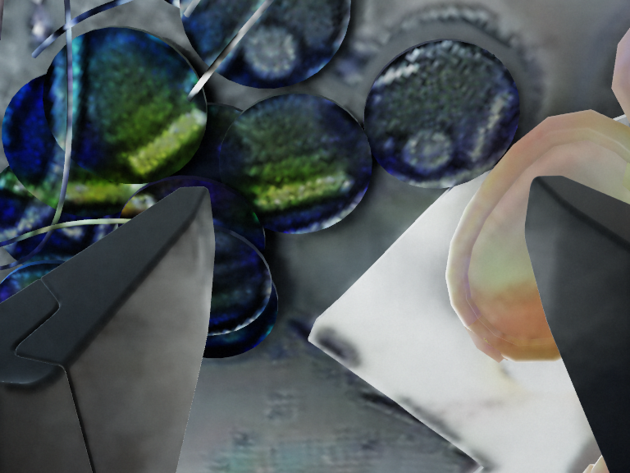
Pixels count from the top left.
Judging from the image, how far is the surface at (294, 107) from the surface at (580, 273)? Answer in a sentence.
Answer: The distance separating the surface at (294, 107) and the surface at (580, 273) is roughly 78 mm.
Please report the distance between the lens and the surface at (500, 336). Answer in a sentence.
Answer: From where the picture was taken, the surface at (500, 336) is about 157 mm away.
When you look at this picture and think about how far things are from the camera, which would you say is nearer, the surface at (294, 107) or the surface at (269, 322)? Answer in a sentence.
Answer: Checking the surface at (294, 107) against the surface at (269, 322), the one with less depth is the surface at (294, 107).
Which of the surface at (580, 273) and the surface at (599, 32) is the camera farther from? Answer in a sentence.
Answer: For the surface at (580, 273) versus the surface at (599, 32), the deeper object is the surface at (599, 32).
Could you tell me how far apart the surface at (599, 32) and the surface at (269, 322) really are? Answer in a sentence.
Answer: The straight-line distance between the surface at (599, 32) and the surface at (269, 322) is 99 mm.
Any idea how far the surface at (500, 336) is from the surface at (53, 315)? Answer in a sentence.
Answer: From the surface at (500, 336) to the surface at (53, 315) it is 112 mm.
